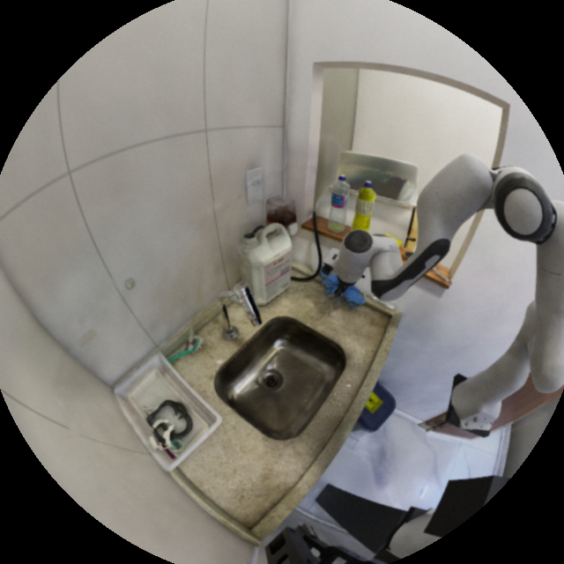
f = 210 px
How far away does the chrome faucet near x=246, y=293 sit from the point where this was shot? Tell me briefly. Approximately 42.5 cm.
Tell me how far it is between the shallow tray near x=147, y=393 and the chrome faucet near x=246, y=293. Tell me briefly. Around 42.8 cm, point to point.
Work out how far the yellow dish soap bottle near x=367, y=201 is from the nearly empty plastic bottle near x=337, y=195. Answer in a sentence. I'd say 10.6 cm.
